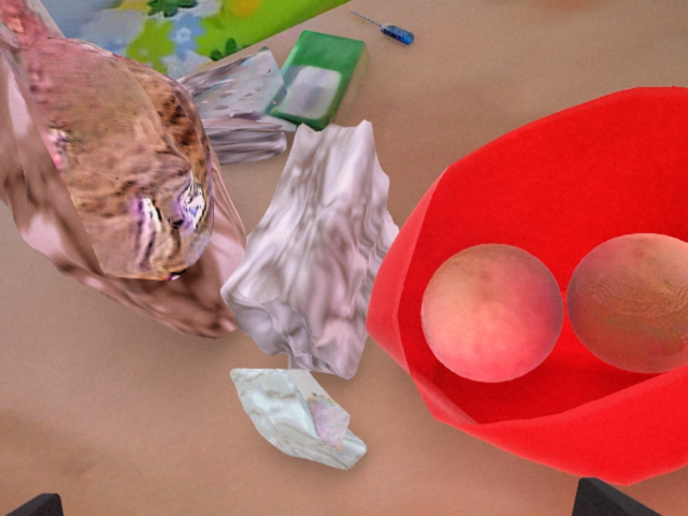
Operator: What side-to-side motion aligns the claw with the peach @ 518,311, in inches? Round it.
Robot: For the peach @ 518,311: 3 in to the right.
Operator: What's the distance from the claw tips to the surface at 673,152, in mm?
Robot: 247 mm.
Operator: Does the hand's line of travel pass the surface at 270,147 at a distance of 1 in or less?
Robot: no
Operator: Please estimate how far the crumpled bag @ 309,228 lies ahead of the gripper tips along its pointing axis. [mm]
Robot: I'd say 208 mm.
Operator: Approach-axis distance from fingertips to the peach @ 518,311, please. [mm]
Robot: I'd say 152 mm.
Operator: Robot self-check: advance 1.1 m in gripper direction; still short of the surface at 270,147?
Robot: no
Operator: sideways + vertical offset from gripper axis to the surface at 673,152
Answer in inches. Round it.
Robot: The in-plane displacement from the gripper axis to the surface at 673,152 amounts to 6 in to the right and 1 in up.
